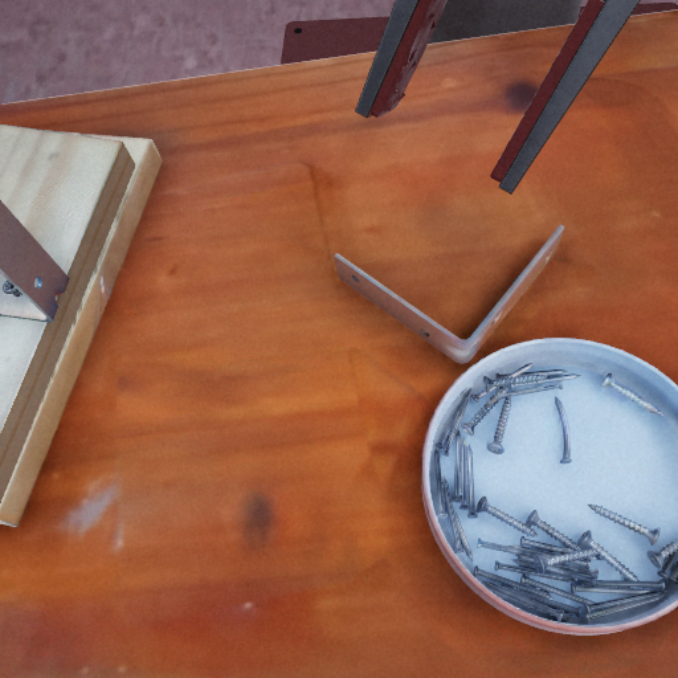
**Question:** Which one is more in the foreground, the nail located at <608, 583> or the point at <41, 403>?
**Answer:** The nail located at <608, 583>.

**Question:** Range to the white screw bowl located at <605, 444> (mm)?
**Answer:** 241 millimeters.

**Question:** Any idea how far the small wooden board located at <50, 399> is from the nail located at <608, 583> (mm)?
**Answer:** 203 millimeters.

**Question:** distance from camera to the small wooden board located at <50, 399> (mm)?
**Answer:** 260 millimeters.

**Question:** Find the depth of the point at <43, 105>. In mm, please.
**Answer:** 345 millimeters.

